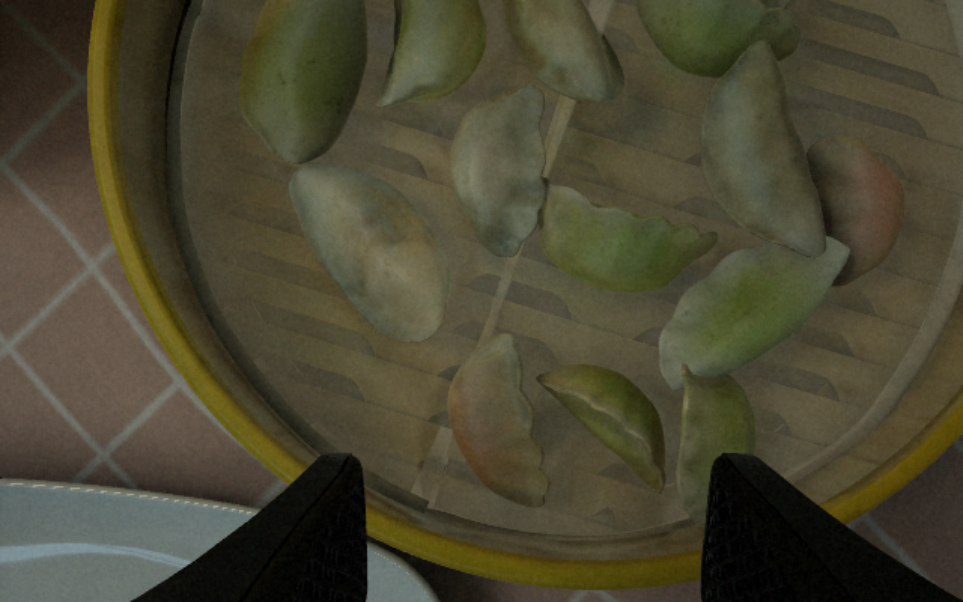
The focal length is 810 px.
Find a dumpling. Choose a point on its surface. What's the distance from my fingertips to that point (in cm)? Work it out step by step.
Where the fingertips would meet: pixel (525, 511), depth ≈ 11.7 cm
Dumpling: pixel (367, 214), depth ≈ 22.0 cm
Ahead = object depth − fingertip depth = 22.0 − 11.7 = 10.3 cm
Right of the fingertips ≈ -3.7 cm
Down from the fingertips ≈ -5.4 cm
Straight-line distance = √(ahead² + right² + down²) = √(10.3² + (-3.7)² + (-5.4)²) = 12.2 cm
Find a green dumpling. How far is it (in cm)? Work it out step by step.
Location: (449, 45)
Edges: (393, 53), (483, 53)
Size in pixels = 483 − 393 = 90 px
True size ≈ 2.6 cm
Depth = focal length × true size ÷ size in pixels = 810 × 2.6 ÷ 90 = 23.4 cm
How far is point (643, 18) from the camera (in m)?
0.238
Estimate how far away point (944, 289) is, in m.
0.231
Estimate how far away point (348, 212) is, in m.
0.220
